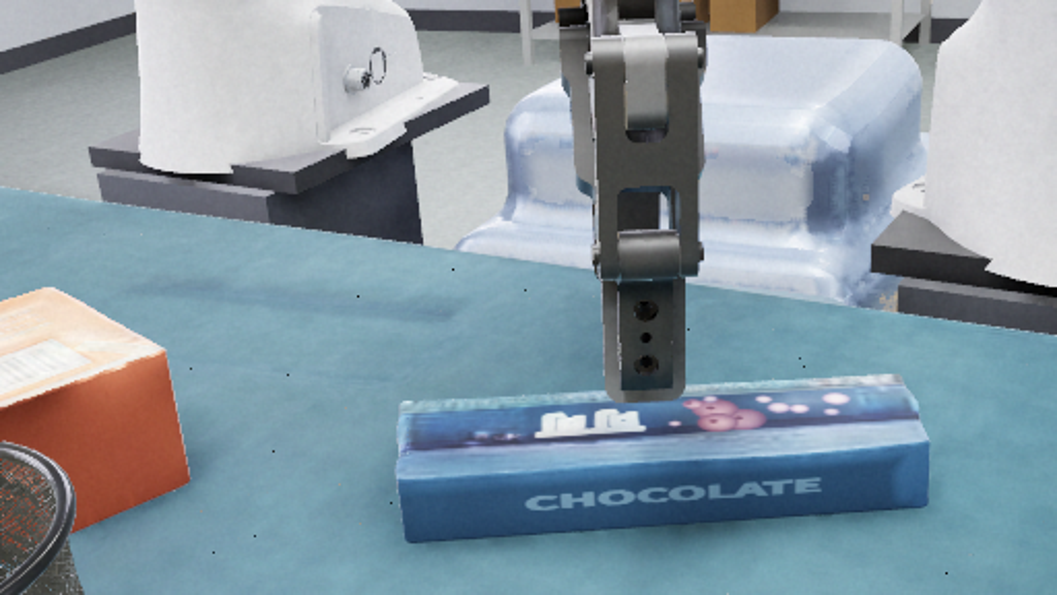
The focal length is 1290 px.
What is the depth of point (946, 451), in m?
0.421
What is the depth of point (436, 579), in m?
0.377
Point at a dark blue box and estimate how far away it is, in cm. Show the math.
Pixel: (451, 457)
Edge pixels: (396, 473), (928, 442)
Size in the image = √((928 − 396)² + (473 − 442)²) = 533 px
True size ≈ 15.9 cm
Distance from the camera = focal length × true size / size in the image = 1290 × 15.9 / 533 = 38.5 cm
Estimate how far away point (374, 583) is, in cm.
37.7
